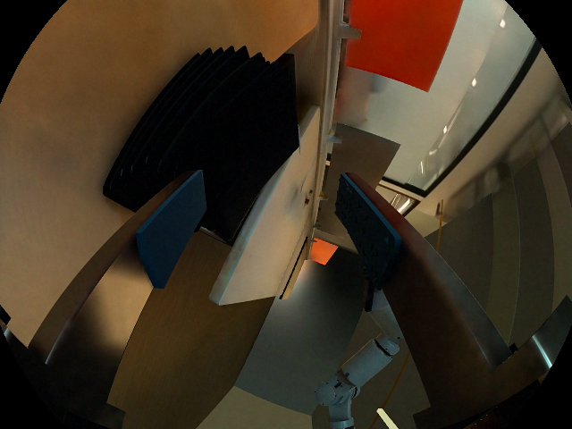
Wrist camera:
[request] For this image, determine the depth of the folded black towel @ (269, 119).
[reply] 187 mm
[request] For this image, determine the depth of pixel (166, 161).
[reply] 125 mm
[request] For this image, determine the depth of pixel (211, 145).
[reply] 142 mm
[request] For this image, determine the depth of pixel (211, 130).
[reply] 137 mm
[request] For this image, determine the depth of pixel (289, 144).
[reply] 252 mm
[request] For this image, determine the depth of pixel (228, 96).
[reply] 154 mm
